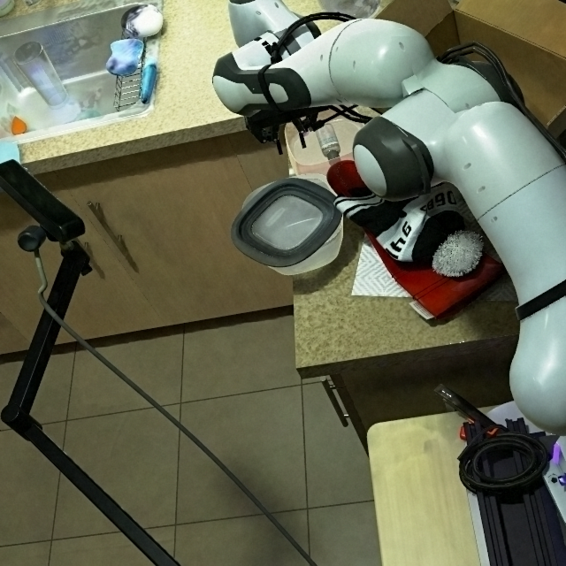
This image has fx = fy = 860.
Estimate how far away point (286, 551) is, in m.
2.11
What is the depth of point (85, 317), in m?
2.44
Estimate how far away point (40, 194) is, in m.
1.07
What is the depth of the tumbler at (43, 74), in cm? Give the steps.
Physical size ≈ 17.5 cm
Endpoints: (21, 45), (66, 103)
Size in the image = sqrt((66 - 21)^2 + (103 - 45)^2) = 73 px
Distance from the camera = focal length * physical size / size in the image = 860 * 17.5 / 73 = 206.2 cm
